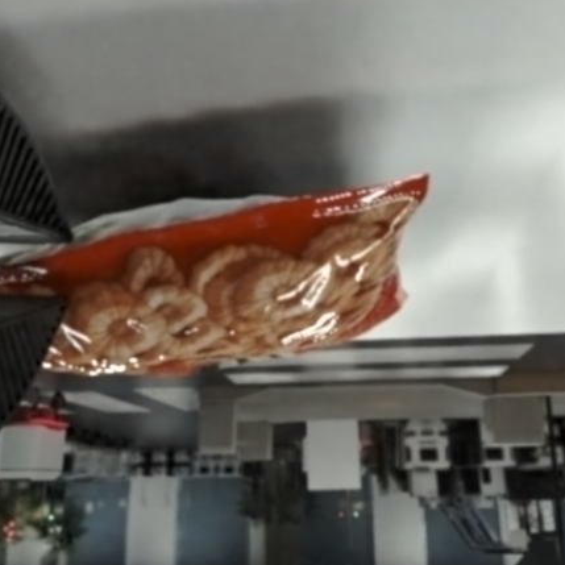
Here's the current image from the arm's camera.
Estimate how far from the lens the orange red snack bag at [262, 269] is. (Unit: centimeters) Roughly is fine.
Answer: 19 cm
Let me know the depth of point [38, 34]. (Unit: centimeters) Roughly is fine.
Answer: 17 cm
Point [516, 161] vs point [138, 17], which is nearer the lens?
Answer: point [138, 17]
